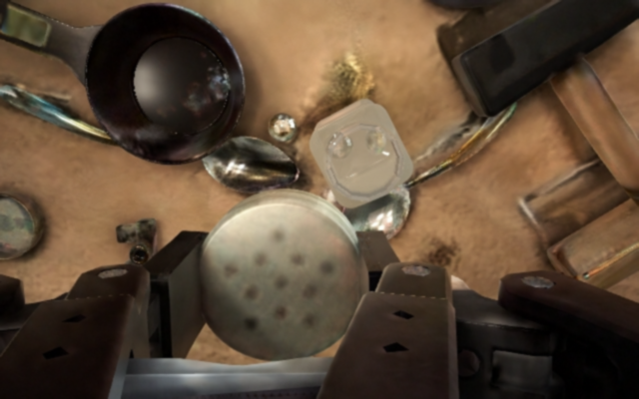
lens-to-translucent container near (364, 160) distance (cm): 24.7
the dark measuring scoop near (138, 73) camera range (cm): 32.9
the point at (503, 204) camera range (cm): 34.9
